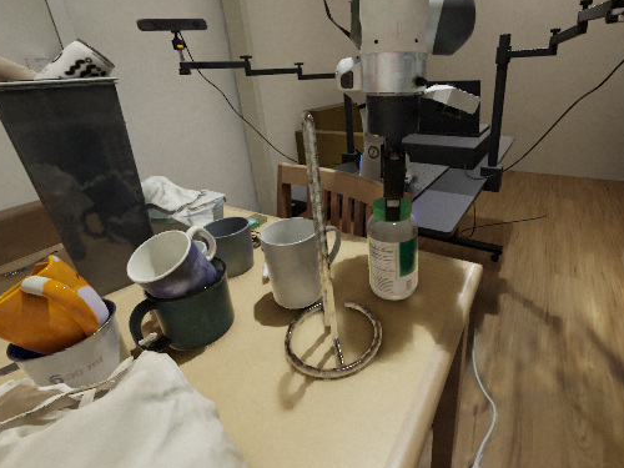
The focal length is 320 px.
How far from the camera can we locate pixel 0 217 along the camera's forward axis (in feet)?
4.323

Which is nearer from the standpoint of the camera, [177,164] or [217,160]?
[177,164]

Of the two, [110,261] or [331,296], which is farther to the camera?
[110,261]

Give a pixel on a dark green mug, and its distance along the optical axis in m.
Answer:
[202, 322], 0.482 m

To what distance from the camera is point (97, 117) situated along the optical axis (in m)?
0.534

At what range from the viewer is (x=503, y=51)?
83.9cm

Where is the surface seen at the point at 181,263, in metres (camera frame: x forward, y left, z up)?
(0.432, 0.149, -0.029)

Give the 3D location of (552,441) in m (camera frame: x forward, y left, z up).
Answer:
(0.990, -0.775, -0.643)

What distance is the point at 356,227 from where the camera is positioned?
31.98 inches

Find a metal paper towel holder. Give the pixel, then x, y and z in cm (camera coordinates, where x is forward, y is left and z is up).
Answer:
[328,292], at (41.6, -3.0, -6.8)

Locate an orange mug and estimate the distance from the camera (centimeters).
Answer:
(40, 317), 40.2 centimeters

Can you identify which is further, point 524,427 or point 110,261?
point 524,427

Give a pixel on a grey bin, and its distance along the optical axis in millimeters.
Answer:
(66, 149), 530 millimeters

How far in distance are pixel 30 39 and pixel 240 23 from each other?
1.033m

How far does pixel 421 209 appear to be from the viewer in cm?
87.9

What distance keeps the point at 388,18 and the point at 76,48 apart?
45.7cm

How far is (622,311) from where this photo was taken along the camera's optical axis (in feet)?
4.371

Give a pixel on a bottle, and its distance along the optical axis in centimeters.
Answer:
(387, 277), 49.3 centimeters

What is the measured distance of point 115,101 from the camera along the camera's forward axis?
537 mm

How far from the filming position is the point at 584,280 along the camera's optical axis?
1542mm

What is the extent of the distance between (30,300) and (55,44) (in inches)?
56.90

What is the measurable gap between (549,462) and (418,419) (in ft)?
3.199
